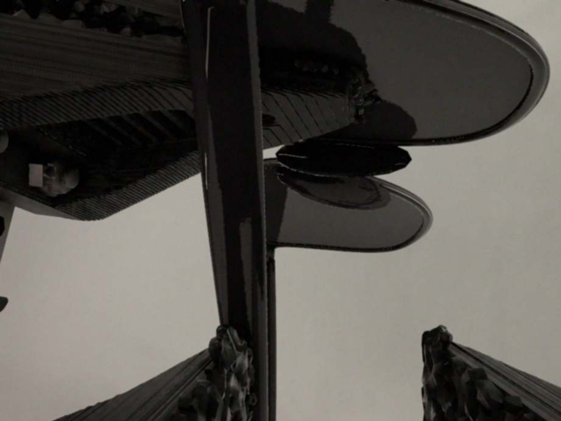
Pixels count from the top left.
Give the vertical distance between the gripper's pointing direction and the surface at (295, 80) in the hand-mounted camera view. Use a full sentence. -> According to the wrist camera, the surface at (295, 80) sits relative to the claw's center line at 1.7 inches up.
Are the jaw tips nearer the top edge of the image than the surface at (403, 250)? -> No.
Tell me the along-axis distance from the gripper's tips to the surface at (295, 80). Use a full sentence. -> In the gripper's forward direction, the gap from the tips to the surface at (295, 80) measures 0.8 inches.
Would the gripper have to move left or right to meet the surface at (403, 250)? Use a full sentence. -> To center on the surface at (403, 250), the arm must translate right.
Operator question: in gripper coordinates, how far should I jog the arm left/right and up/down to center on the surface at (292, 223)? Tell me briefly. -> You'd move 0.4 inches left and 0.5 inches down.
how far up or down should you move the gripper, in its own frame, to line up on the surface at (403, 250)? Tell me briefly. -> Shift 2.6 inches down.
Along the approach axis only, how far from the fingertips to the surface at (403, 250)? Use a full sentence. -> In the pointing direction, the distance still to close between the jaws and the surface at (403, 250) is 8.0 inches.
